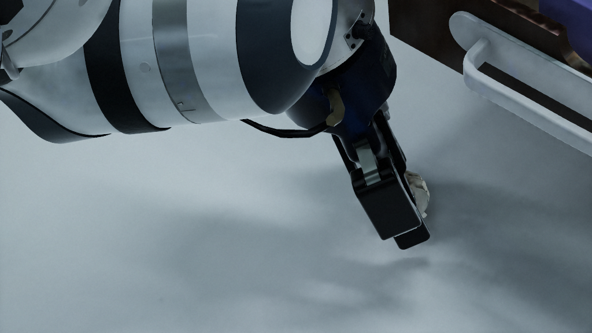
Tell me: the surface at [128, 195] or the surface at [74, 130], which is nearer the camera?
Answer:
surface at [74, 130]
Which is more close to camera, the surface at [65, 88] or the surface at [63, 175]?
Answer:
surface at [65, 88]
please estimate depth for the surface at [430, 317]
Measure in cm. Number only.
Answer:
138
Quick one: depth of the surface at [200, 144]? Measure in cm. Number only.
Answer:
149
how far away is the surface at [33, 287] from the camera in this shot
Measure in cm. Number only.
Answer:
141
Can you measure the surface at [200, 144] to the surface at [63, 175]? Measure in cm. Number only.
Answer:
10
